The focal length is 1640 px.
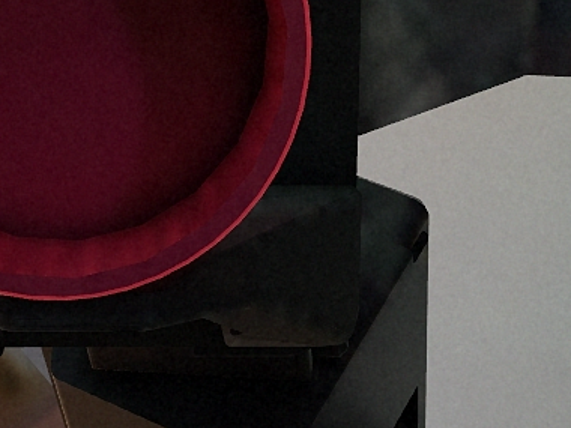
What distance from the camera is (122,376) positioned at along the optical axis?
0.456 metres

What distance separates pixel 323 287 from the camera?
0.634 ft

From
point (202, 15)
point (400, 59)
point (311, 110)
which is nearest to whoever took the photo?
point (202, 15)

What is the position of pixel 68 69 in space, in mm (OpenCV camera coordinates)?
(-20, -13, 147)

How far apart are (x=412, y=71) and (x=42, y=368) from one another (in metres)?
1.151

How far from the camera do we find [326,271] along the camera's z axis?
194 mm

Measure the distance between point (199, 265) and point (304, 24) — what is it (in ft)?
0.090

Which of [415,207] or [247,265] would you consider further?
[415,207]

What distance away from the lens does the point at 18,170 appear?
14.8 cm

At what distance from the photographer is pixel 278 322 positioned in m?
0.185

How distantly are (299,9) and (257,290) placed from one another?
0.042 metres

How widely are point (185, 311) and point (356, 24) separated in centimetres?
7.5

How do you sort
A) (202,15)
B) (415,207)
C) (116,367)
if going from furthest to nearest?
(415,207)
(116,367)
(202,15)

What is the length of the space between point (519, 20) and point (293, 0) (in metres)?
0.113

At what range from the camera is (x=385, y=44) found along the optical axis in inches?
9.39

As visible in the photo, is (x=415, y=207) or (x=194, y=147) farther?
(x=415, y=207)

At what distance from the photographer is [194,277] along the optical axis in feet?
0.482

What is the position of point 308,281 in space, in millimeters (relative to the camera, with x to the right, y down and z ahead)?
(3, 8, 186)

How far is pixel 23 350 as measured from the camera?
1361 millimetres

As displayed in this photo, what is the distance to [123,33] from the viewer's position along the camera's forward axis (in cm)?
14.7

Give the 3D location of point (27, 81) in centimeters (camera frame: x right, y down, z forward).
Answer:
(-2.3, -1.2, 14.7)
